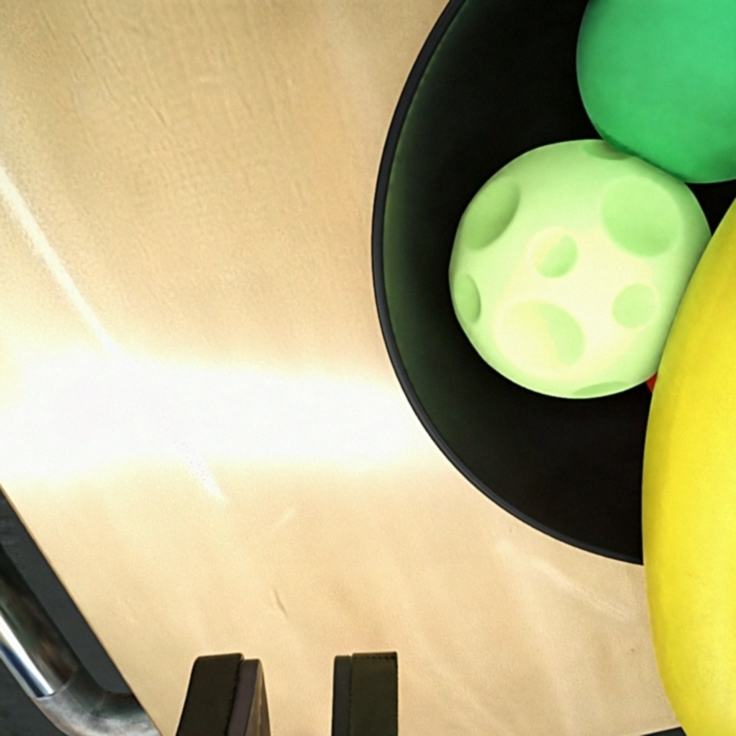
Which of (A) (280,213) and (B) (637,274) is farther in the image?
(A) (280,213)

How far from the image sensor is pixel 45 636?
337mm

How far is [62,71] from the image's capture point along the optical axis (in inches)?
8.45

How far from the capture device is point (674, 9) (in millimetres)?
154

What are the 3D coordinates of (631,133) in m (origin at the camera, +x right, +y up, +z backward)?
(0.058, 0.052, -0.173)

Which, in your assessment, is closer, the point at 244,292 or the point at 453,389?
the point at 453,389

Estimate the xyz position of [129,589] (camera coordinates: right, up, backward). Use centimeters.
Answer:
(-8.9, -8.3, -29.1)

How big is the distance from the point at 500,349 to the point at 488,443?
31 millimetres

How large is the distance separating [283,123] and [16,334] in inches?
4.31

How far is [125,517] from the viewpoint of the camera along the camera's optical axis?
0.28 meters

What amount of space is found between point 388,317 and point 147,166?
0.321 feet

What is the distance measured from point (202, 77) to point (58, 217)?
0.06 metres

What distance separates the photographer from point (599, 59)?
170 mm

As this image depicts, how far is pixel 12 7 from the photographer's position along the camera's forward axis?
0.21 m

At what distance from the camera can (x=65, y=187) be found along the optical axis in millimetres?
228

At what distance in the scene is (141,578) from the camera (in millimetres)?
288

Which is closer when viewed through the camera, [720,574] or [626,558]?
[720,574]
